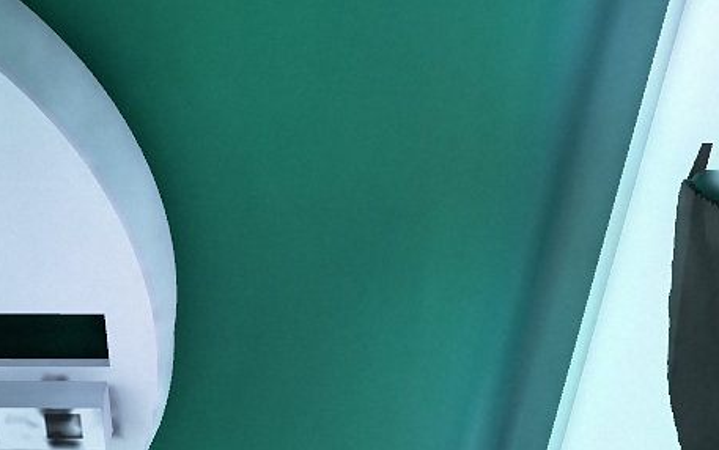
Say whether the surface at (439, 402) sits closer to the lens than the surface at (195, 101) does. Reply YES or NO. NO
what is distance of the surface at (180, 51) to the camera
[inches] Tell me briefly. Estimated at 6.3 in.
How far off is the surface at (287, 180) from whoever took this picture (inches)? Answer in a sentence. That's 6.6 in.
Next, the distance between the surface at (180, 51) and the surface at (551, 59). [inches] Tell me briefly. 1.7 in or so.
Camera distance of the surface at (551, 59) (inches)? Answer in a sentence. It's about 6.3 in away.
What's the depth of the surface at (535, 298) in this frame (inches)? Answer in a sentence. I'd estimate 7.0 in.
